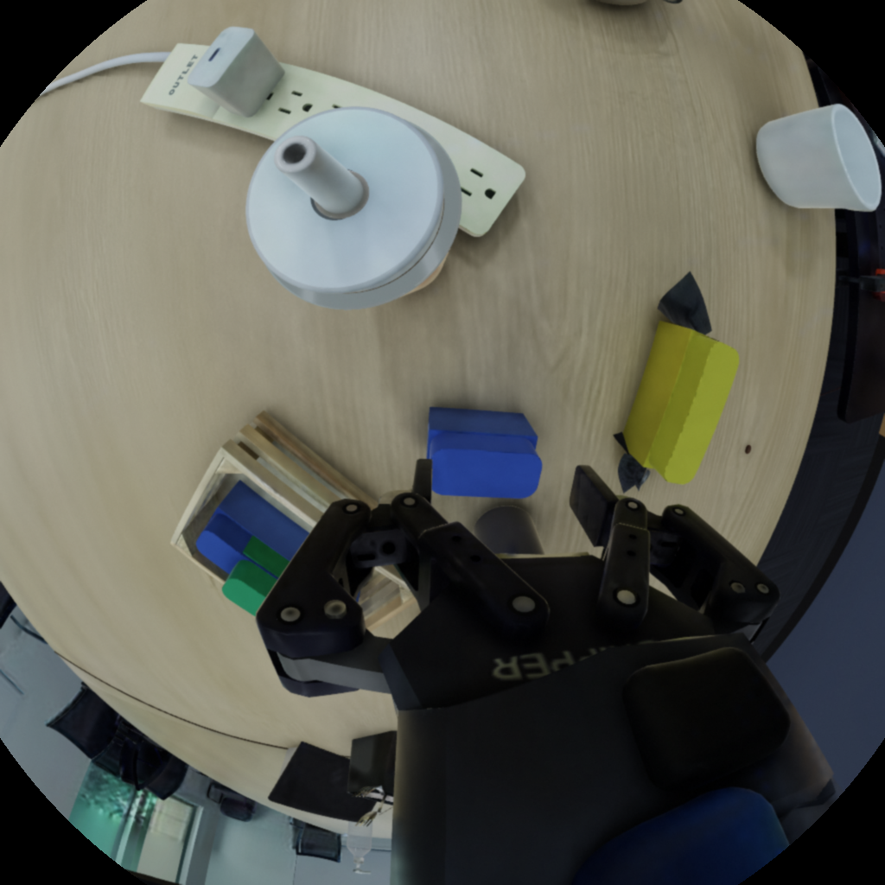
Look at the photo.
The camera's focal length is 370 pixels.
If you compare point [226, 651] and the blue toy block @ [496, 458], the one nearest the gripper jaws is the blue toy block @ [496, 458].
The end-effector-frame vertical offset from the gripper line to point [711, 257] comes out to 5.2in up.
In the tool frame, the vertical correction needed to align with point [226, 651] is 12.1in down.
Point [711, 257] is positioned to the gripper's right.
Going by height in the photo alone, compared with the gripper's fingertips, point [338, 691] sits lower.
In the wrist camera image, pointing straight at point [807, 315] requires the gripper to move up.
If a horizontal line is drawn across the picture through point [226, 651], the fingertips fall above it.
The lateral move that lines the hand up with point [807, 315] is 12.1in right.
